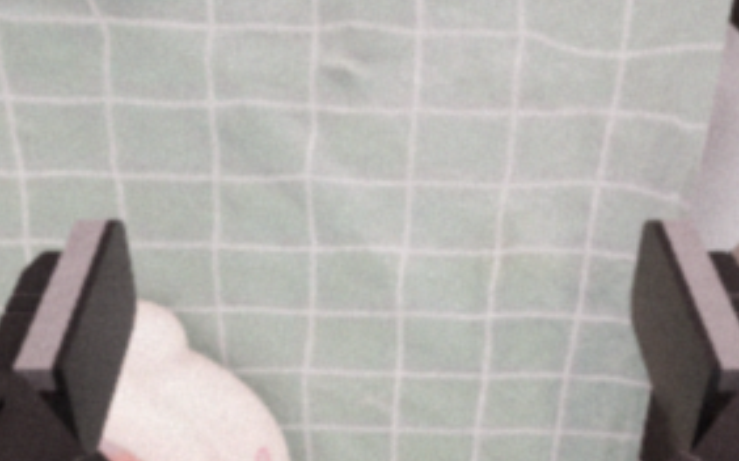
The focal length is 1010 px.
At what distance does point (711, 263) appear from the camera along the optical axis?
15.2 cm

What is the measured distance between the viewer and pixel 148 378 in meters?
0.509

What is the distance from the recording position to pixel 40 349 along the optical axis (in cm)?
13.7

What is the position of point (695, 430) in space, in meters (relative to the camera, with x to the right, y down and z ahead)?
(0.045, 0.028, 0.141)

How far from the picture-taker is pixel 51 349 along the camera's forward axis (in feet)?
0.450

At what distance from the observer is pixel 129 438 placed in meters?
0.504

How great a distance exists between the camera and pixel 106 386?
15.6 cm

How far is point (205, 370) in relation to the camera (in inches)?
20.57

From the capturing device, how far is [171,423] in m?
0.510

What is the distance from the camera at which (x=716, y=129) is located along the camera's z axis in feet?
3.581

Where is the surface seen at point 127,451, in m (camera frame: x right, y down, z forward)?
(-0.121, 0.110, 0.508)
